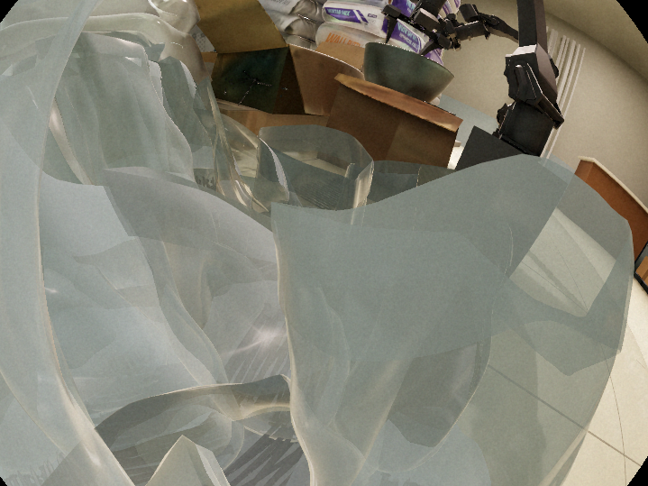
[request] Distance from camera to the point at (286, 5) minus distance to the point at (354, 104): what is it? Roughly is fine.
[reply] 28 cm.
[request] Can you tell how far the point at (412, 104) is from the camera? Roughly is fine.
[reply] 47 cm.
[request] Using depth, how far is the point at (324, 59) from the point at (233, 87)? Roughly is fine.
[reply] 24 cm.
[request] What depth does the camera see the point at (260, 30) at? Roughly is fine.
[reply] 43 cm.
